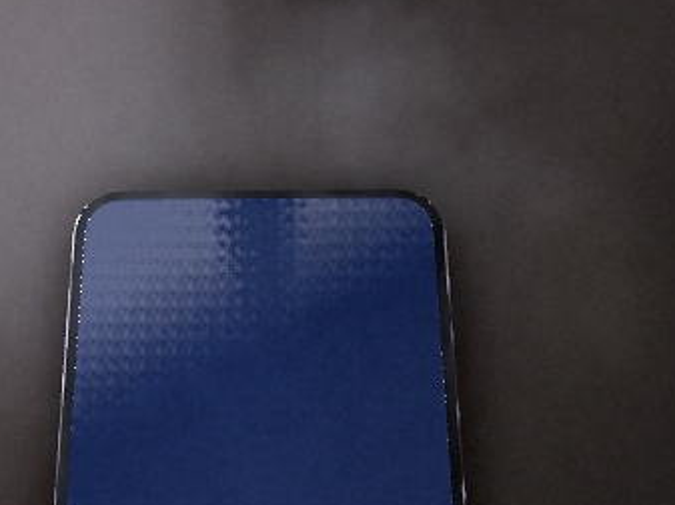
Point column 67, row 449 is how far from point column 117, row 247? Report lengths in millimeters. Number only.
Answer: 41
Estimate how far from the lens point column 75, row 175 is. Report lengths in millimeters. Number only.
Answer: 177
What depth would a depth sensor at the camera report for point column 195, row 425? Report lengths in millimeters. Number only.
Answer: 147
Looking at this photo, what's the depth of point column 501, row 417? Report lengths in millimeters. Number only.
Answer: 161
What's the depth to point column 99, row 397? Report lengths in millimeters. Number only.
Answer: 148
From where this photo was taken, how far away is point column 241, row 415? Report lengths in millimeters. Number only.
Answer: 149
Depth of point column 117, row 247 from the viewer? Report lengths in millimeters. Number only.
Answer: 160
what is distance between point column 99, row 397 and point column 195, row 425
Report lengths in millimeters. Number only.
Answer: 19
